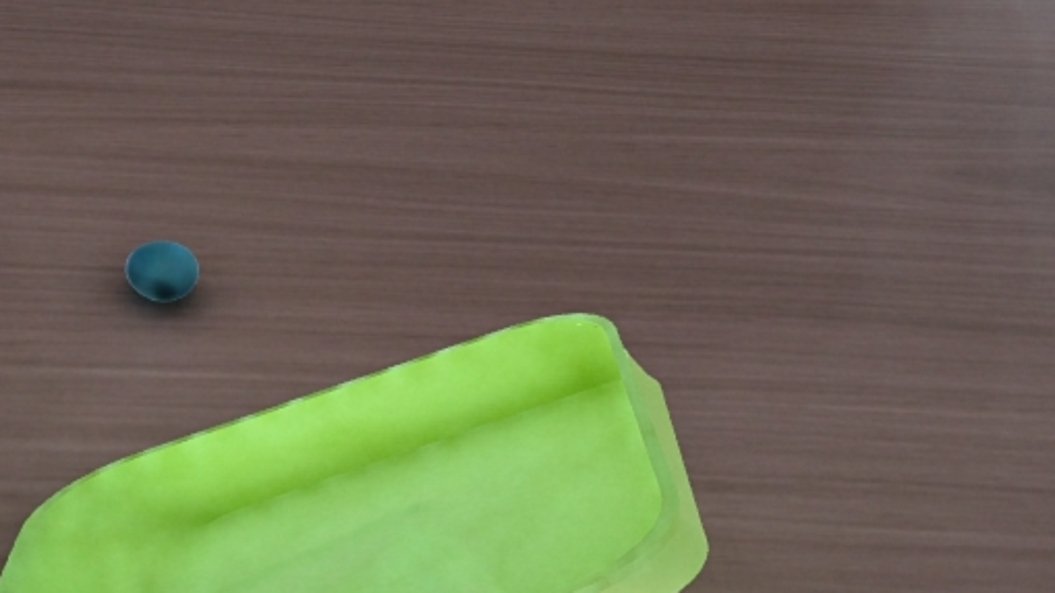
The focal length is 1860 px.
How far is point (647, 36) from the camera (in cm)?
56.6
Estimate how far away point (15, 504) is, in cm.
31.7
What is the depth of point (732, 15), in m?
0.59
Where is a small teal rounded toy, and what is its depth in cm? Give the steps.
Location: (160, 272)
Endpoints: (126, 271), (198, 271)
Size in pixels = 198 − 126 = 72 px
Physical size ≈ 1.5 cm
Depth = focal length × physical size / size in pixels = 1860 × 1.5 / 72 = 38.8 cm
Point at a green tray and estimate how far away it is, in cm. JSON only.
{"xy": [382, 581], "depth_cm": 26.4}
